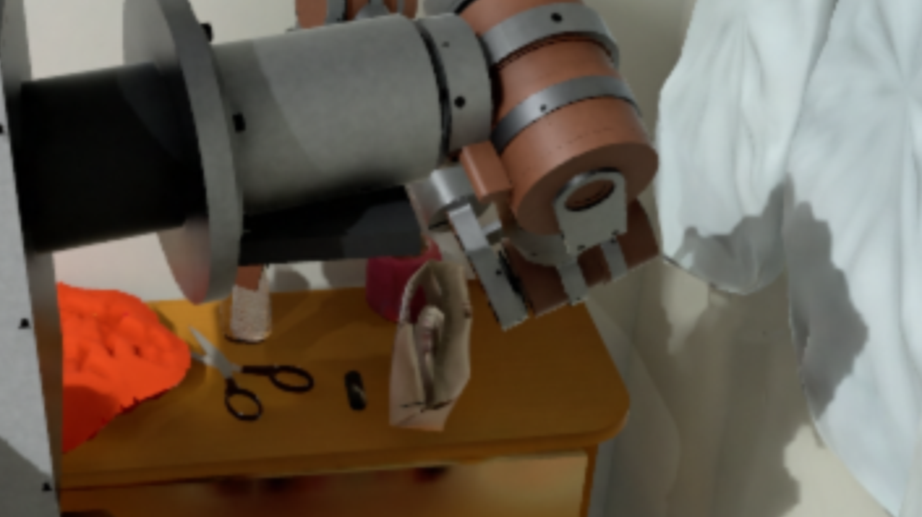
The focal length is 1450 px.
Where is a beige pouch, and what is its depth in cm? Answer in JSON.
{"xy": [458, 312], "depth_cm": 146.5}
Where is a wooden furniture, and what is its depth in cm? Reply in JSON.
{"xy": [492, 489], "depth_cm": 147.1}
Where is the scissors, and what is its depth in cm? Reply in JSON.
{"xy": [215, 353], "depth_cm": 155.4}
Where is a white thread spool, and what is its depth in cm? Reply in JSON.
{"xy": [257, 306], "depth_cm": 146.6}
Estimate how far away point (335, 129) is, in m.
0.76
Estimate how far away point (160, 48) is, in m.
0.74
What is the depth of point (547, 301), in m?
1.17
